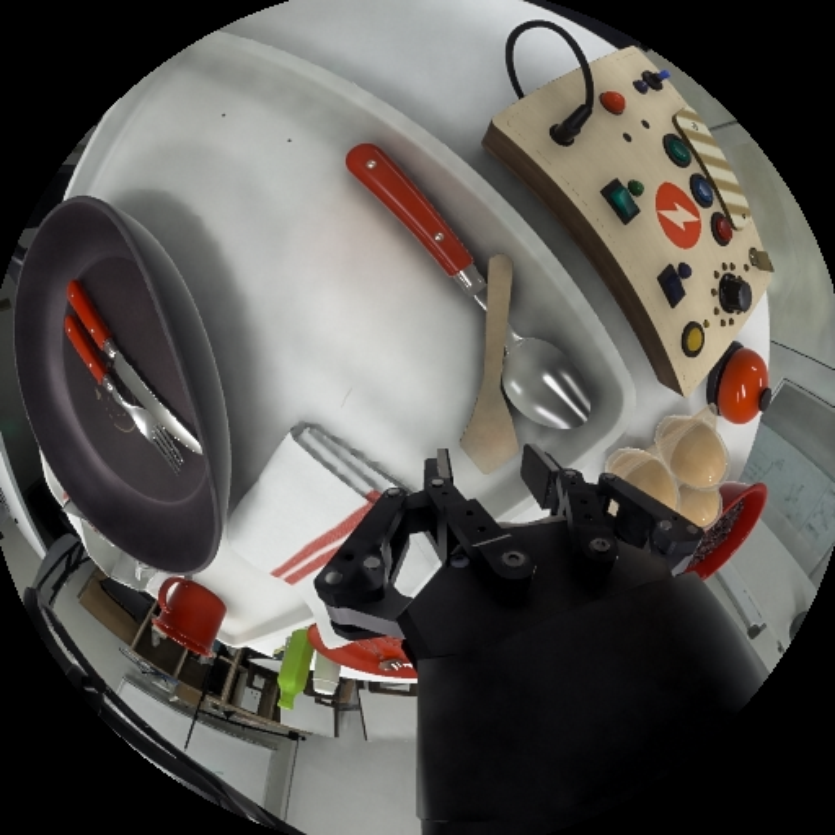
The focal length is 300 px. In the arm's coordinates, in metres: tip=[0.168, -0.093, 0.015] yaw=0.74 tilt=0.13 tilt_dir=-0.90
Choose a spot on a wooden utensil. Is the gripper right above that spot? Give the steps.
Wooden utensil: at (494, 431)
Going straight down, the gripper lands at: (481, 450)
Gap right in the picture ≈ 0.006 m
Gap up in the picture ≈ 0.014 m
Picture right, in the arm's axes = (cos(yaw), sin(yaw)) = (cos(0.74), sin(0.74)) = (0.738, 0.674)
Picture up, in the arm's axes = (-sin(yaw), cos(yaw)) = (-0.674, 0.738)
Move = gap right * picture right + gap up * picture up = 0.006 * (0.738, 0.674) + 0.014 * (-0.674, 0.738) = (-0.005, 0.014) m
Goal = tip + move = (0.168, -0.093) + (-0.005, 0.014) = (0.163, -0.079) m
Length of the move = sqrt((-0.005)^2 + 0.014^2) = 0.015 m
Lined up (within 0.02 m)? 0.015 < 0.02, so yes
